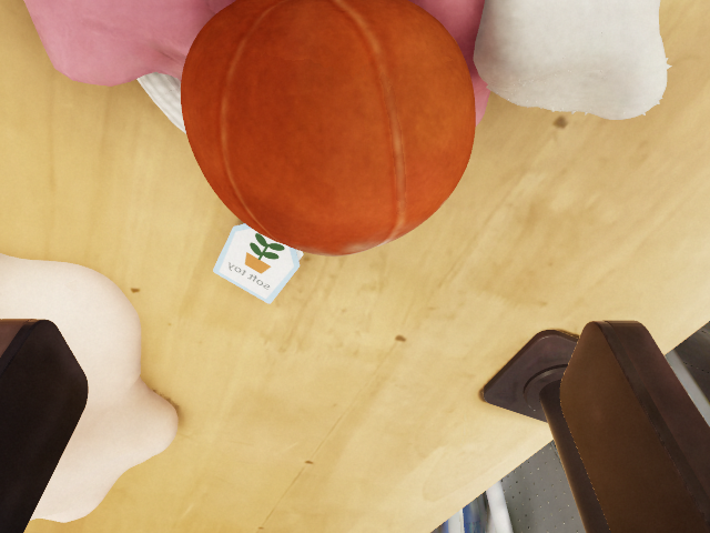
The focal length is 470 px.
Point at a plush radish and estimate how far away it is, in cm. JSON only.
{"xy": [383, 140], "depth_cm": 10.3}
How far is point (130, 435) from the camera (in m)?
0.274
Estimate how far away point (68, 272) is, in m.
0.228
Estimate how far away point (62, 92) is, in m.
0.176
